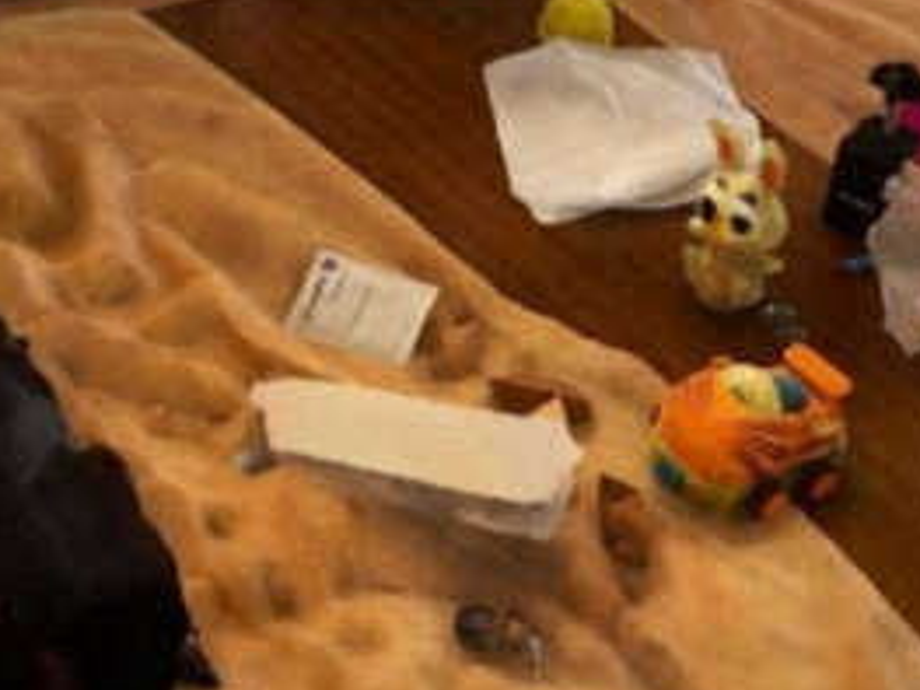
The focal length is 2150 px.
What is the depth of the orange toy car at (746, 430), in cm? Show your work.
Real size ≈ 12.0 cm
Edge pixels: (651, 424), (846, 437)
Size in the image = √((846 − 651)² + (437 − 424)²) = 195 px
Distance from the camera = focal length × real size ÷ size in the image = 2150 × 12.0 ÷ 195 = 132.3 cm
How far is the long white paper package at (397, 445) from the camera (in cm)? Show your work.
Real size ≈ 17.9 cm
Edge pixels: (258, 413), (573, 486)
Size in the image = √((573 − 258)² + (486 − 413)²) = 323 px
Distance from the camera = focal length × real size ÷ size in the image = 2150 × 17.9 ÷ 323 = 119.1 cm
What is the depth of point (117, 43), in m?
1.555
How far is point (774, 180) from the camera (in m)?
1.374
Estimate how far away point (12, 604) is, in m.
1.066
